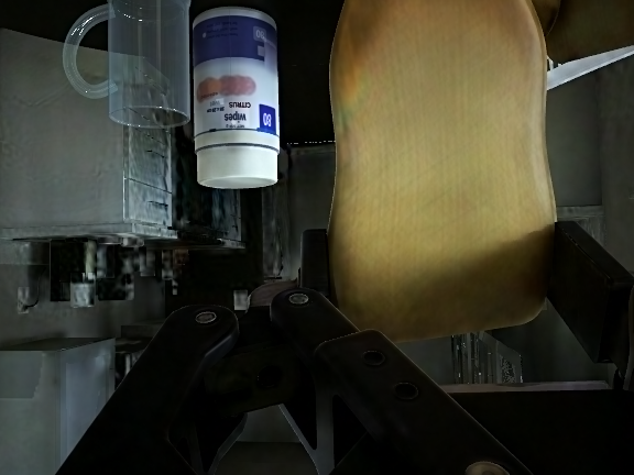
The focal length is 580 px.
- Are the camera and the white canister at 241,68 less than 900 millimeters apart?
- yes
- Measure the straight-line distance from point 279,380 to point 441,72.
- 85 millimeters
- What depth would a depth sensor at the camera report for the clear mug at 140,76?
- 602 millimeters
- What is the distance between the camera and point 279,380?
- 117 millimeters
- What's the depth of point 633,117 in this frame?
- 1799 millimeters
- From where this photo was taken, how far away is point 324,322?
- 109 millimeters
- Estimate the distance between the camera and point 569,19.
- 214 millimeters
